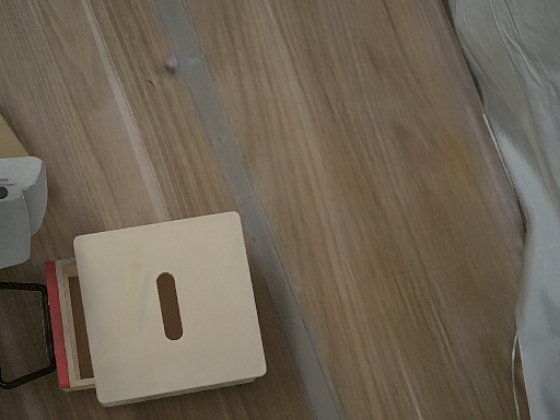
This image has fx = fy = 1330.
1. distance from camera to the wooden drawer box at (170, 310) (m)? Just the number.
1.26
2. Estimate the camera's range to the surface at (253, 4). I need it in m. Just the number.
1.34
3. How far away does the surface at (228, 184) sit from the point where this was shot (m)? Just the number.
1.30
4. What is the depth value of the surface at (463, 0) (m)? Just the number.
1.32
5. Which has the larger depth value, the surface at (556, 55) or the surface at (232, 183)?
surface at (232, 183)
